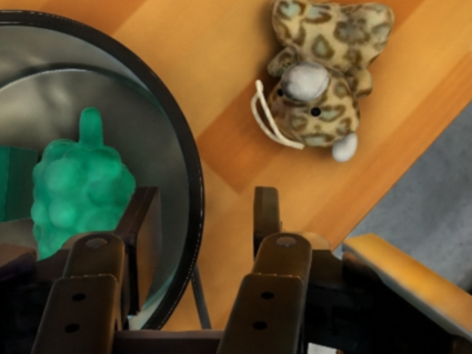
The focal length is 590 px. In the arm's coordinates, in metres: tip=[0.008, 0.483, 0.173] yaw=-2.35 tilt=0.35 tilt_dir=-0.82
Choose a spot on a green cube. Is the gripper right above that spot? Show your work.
Green cube: at (0, 181)
Spot straight below the gripper: (221, 209)
Gap right in the image: about -0.081 m
Gap up in the image: about 0.013 m
Image right, in the arm's axes = (cos(yaw), sin(yaw)) = (cos(-2.35), sin(-2.35)) = (-0.703, -0.711)
Image up, in the arm's axes = (-sin(yaw), cos(yaw)) = (0.711, -0.703)
Move = gap right * image right + gap up * image up = -0.081 * (-0.703, -0.711) + 0.013 * (0.711, -0.703) = (0.066, 0.048) m
New position = tip + move = (0.008, 0.483) + (0.066, 0.048) = (0.074, 0.531) m
Distance to move = sqrt(0.066^2 + 0.048^2) = 0.082 m
Lined up (within 0.02 m)? 0.082 >= 0.02, so no
